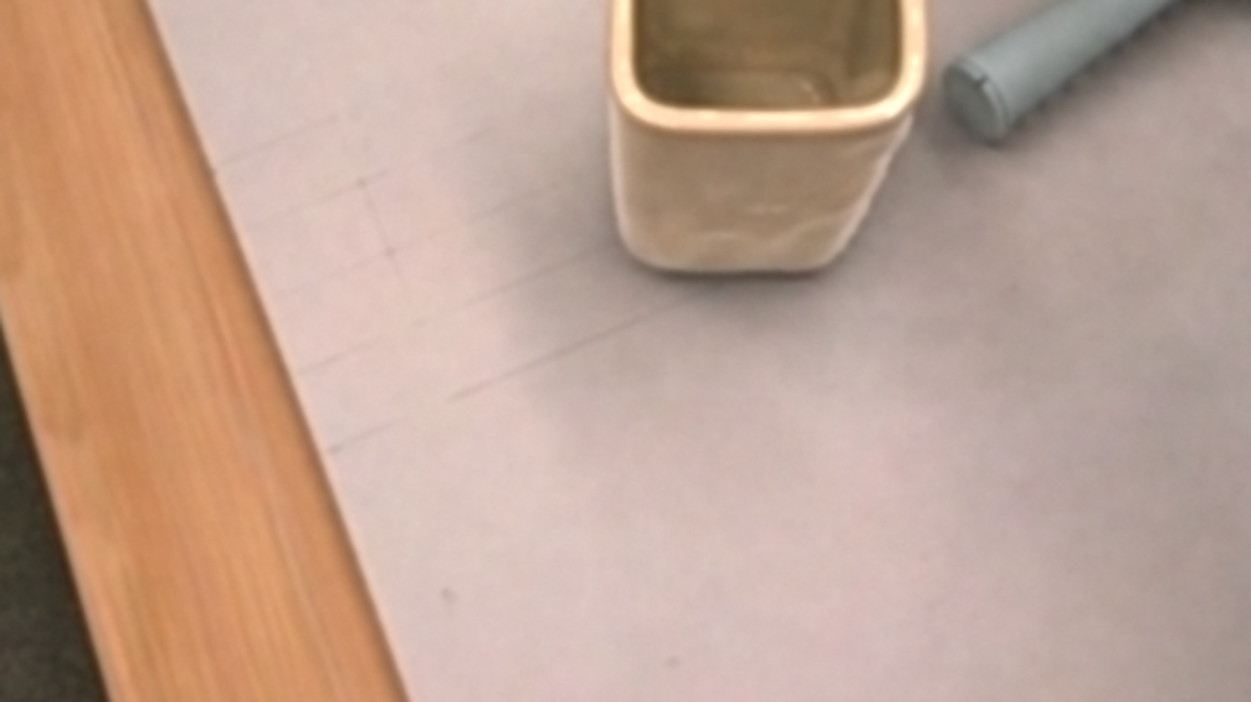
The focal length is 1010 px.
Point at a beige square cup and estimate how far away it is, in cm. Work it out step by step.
Location: (794, 124)
Edges: (609, 63), (927, 63)
Apparent size = 927 - 609 = 318 px
True size ≈ 7.9 cm
Distance from the camera = focal length × true size / apparent size = 1010 × 7.9 / 318 = 25.1 cm
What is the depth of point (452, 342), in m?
0.35
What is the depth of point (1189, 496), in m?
0.33
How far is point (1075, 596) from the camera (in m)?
0.32
